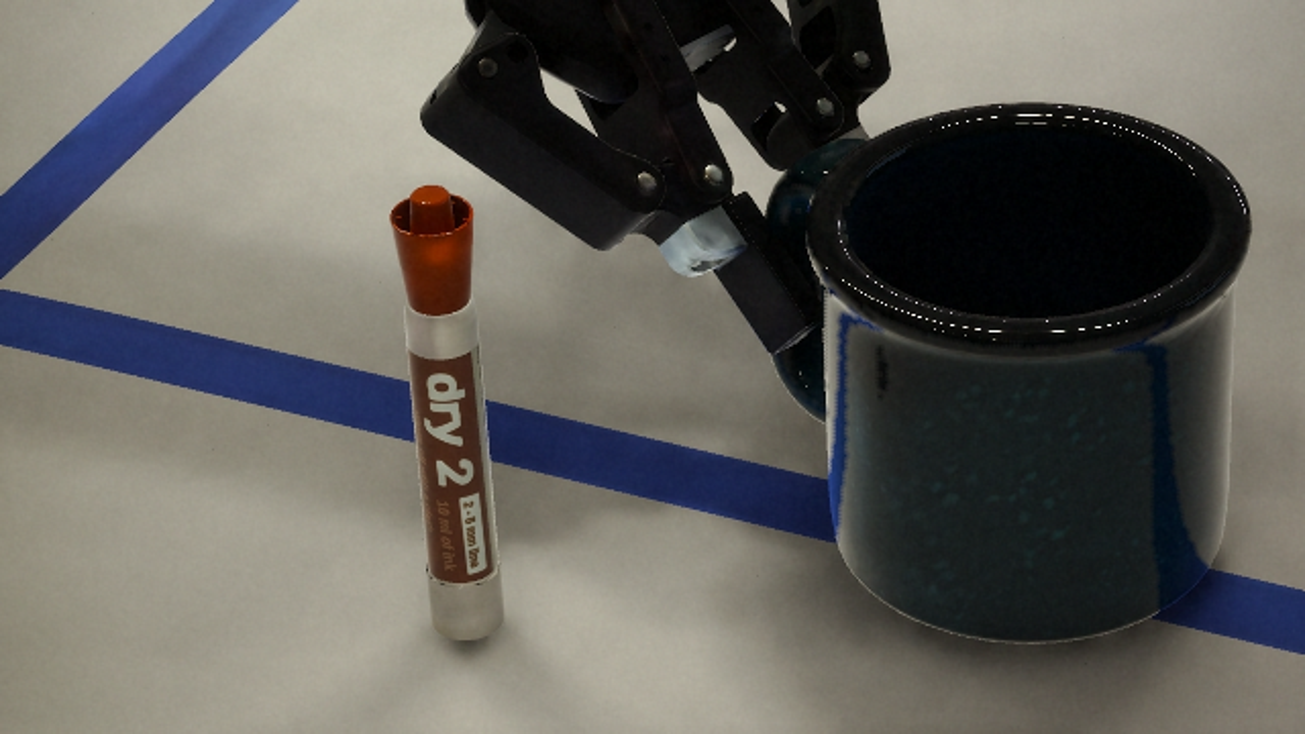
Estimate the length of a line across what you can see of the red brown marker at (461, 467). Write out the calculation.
Actual span: about 1.7 cm
Endpoints: (418, 472), (490, 465)
Span in the image = sqrt((490 - 418)^2 + (472 - 465)^2) = 72 px
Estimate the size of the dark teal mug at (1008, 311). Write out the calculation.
Actual span: about 13.2 cm
Endpoints: (1008, 101), (1008, 642)
Span in the image = 642 - 101 = 541 px
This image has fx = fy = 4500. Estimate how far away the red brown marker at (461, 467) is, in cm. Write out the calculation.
Depth = focal length * actual span / span in the image = 4500 * 1.7 / 72 = 106.2 cm
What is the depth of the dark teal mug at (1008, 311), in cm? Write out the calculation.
Depth = focal length * actual span / span in the image = 4500 * 13.2 / 541 = 109.8 cm
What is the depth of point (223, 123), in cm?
128.2
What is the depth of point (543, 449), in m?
1.142
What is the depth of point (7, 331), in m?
1.199
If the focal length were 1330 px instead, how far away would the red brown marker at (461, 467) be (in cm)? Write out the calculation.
Depth = focal length * actual span / span in the image = 1330 * 1.7 / 72 = 31.4 cm
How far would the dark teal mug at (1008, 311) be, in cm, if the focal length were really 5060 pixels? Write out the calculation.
Depth = focal length * actual span / span in the image = 5060 * 13.2 / 541 = 123.5 cm
